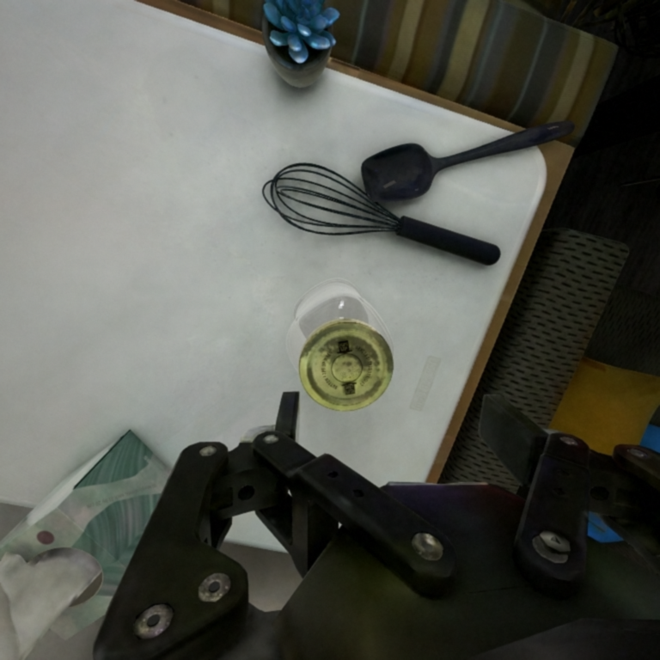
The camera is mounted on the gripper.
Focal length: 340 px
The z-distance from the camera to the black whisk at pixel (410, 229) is 35.4 cm.
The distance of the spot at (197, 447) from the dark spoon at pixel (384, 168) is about 33.6 cm.
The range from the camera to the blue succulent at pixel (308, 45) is 29.0 cm.
